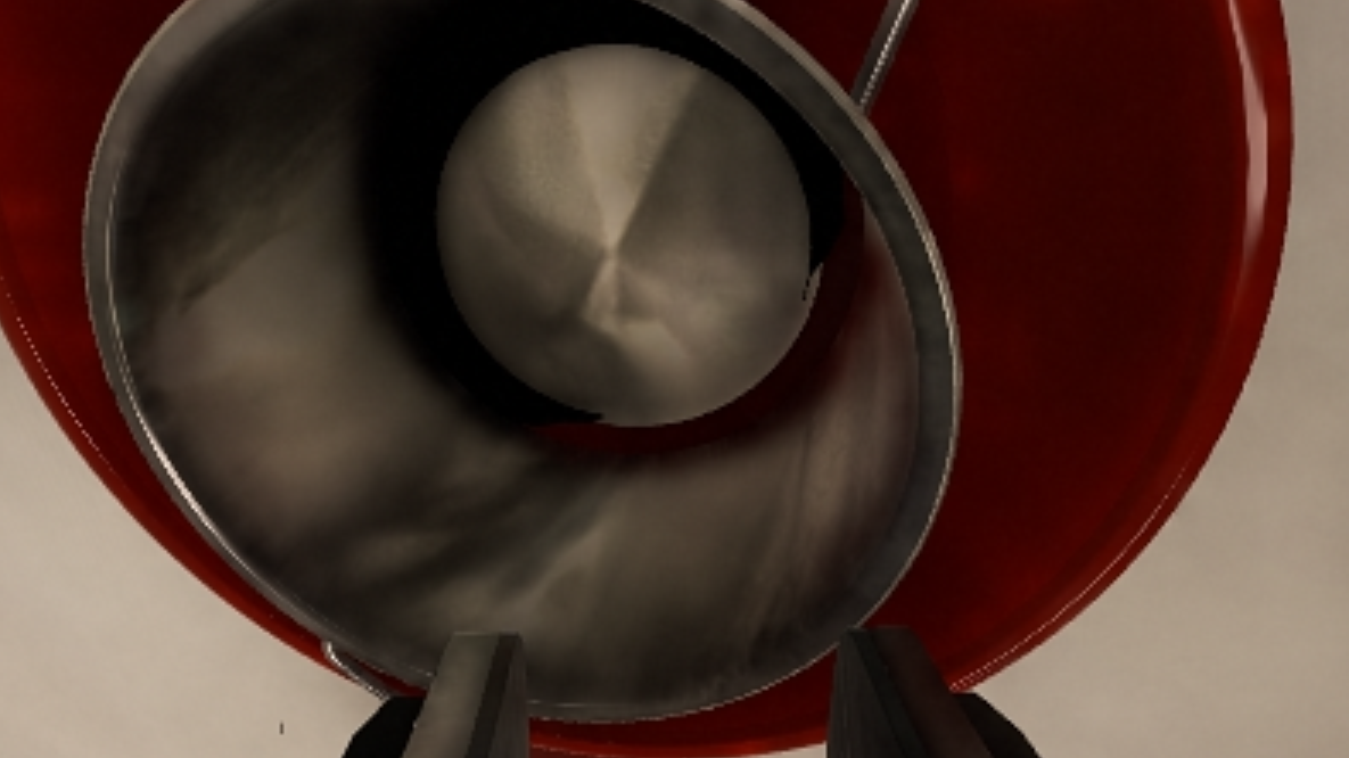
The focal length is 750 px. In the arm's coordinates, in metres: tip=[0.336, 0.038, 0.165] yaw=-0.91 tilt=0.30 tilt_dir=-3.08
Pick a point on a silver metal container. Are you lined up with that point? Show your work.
Silver metal container: at (773, 513)
Going straight down, the gripper lands at: (727, 364)
Gap right in the picture ~ 0.010 m
Gap up in the picture ~ -0.008 m
Picture right, in the arm's axes = (cos(yaw), sin(yaw)) = (cos(-0.91), sin(-0.91)) = (0.614, -0.790)
Picture up, in the arm's axes = (-sin(yaw), cos(yaw)) = (0.790, 0.614)
Move = gap right * picture right + gap up * picture up = 0.010 * (0.614, -0.790) + (-0.008) * (0.790, 0.614) = (0.000, -0.013) m
New position = tip + move = (0.336, 0.038) + (0.000, -0.013) = (0.336, 0.025) m
Length of the move = sqrt(0.000**2 + (-0.013)**2) = 0.013 m
Lined up (within 0.02 m)? 0.013 < 0.02, so yes
